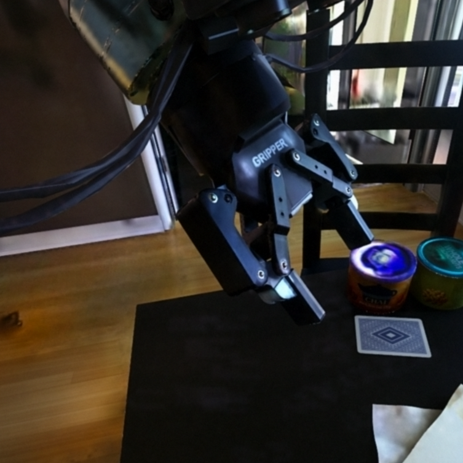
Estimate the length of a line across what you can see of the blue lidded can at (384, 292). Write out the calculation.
Real span ≈ 8.0 cm
Endpoints: (346, 285), (406, 296)
Span in the image = √((406 - 346)² + (296 - 285)²) = 61 px
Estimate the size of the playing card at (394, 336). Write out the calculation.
Real span ≈ 8.8 cm
Endpoints: (356, 334), (426, 338)
Span in the image = √((426 - 356)² + (338 - 334)²) = 70 px
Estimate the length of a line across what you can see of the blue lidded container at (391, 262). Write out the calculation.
Real span ≈ 8.6 cm
Endpoints: (349, 254), (416, 268)
Span in the image = √((416 - 349)² + (268 - 254)²) = 68 px
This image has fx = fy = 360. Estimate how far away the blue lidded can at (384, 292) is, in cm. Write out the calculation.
Depth = focal length × real span / span in the image = 360 × 8.0 / 61 = 47.2 cm
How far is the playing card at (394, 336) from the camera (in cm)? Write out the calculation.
Depth = focal length × real span / span in the image = 360 × 8.8 / 70 = 45.3 cm
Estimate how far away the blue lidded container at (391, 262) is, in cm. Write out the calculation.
Depth = focal length × real span / span in the image = 360 × 8.6 / 68 = 45.5 cm
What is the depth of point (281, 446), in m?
0.359
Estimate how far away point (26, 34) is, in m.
1.419
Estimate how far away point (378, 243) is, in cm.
50.6
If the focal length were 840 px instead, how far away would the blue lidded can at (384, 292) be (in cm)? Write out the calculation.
Depth = focal length × real span / span in the image = 840 × 8.0 / 61 = 110.2 cm
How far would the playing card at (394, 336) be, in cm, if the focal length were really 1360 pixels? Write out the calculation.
Depth = focal length × real span / span in the image = 1360 × 8.8 / 70 = 171.0 cm
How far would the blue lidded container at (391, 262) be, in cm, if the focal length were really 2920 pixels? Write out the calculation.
Depth = focal length × real span / span in the image = 2920 × 8.6 / 68 = 369.3 cm
